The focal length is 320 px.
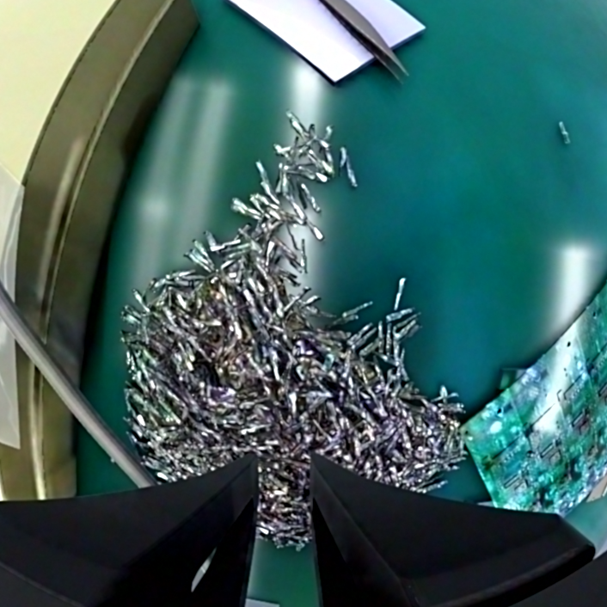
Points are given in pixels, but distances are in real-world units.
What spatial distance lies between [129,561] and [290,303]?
11.4cm

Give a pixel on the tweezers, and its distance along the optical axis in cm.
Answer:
(337, 9), 11.1 cm

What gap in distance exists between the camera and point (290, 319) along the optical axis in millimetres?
134

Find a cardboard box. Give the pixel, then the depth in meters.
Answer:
(102, 152), 0.102 meters

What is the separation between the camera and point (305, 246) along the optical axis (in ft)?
0.436

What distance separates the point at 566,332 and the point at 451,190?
0.327 ft

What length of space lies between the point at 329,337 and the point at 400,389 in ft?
0.131

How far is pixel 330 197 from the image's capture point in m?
0.131

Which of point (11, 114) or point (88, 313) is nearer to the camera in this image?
point (11, 114)

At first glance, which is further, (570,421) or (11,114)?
(570,421)

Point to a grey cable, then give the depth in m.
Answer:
[78,408], 0.080 m

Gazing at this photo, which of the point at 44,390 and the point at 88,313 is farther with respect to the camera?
the point at 88,313

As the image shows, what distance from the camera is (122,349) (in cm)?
13.5

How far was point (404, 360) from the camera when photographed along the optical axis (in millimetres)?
138

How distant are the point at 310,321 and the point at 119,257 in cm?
9.3

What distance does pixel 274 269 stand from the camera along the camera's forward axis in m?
0.128

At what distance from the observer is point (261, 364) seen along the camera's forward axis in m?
0.127

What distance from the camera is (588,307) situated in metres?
0.132

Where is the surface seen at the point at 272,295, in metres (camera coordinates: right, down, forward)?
(-0.013, -0.003, 0.133)

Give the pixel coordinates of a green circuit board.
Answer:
[588,385]

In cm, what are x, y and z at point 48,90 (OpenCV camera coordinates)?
(-8.5, -6.8, 6.6)
